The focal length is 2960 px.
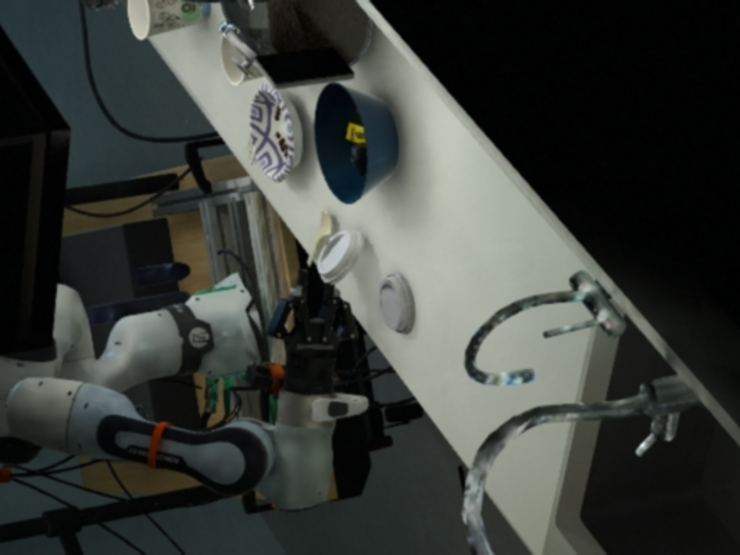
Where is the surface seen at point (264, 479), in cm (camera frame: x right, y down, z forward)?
(-15.7, 30.0, 439.4)

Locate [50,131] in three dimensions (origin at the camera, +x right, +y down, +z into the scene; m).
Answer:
(-0.393, -0.180, 3.645)

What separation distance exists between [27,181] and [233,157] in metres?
1.424

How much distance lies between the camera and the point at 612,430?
3.922 metres

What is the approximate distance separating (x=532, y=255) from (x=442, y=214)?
255 mm

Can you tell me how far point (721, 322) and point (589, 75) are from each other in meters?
0.559

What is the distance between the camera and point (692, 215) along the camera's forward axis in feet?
12.074

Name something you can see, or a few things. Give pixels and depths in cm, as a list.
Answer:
- dark blue bowl (331, 117): 430.5 cm
- coffee lid (399, 296): 425.7 cm
- patterned paper bowl (265, 154): 459.3 cm

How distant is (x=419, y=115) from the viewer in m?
4.150

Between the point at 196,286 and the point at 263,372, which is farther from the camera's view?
the point at 196,286

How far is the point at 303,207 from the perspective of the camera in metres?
4.557

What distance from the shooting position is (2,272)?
373.8 cm

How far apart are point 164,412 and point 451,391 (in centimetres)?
128.3

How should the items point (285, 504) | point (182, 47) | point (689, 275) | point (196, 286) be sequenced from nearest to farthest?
point (689, 275) → point (285, 504) → point (182, 47) → point (196, 286)

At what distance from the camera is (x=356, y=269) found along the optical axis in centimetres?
441.8

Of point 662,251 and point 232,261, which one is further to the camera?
point 232,261

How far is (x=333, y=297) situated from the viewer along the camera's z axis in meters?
4.371

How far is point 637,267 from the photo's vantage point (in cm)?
356.2
